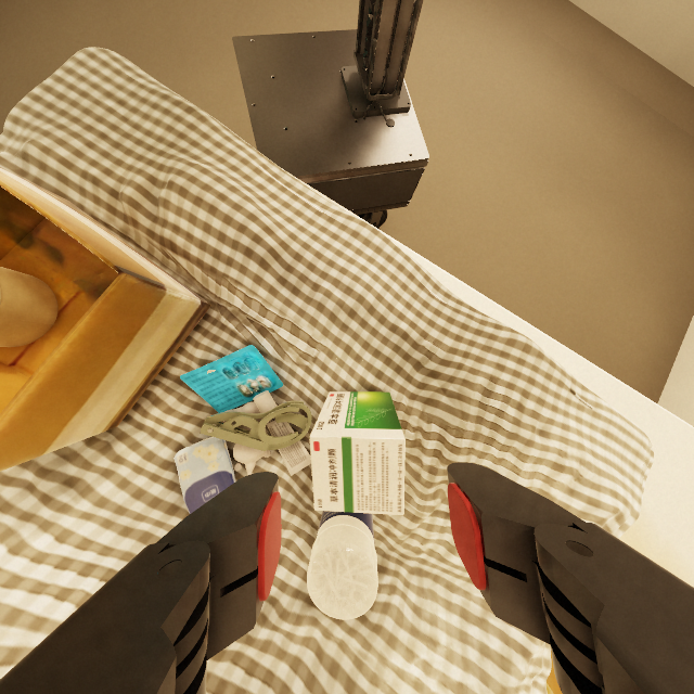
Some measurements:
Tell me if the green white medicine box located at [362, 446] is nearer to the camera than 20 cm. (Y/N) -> Y
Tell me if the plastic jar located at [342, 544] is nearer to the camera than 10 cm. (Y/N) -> N
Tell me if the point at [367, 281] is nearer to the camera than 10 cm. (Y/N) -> N
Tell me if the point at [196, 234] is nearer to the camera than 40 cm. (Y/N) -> Y
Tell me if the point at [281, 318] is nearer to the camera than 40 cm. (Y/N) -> Y
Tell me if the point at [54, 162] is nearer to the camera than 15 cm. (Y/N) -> N
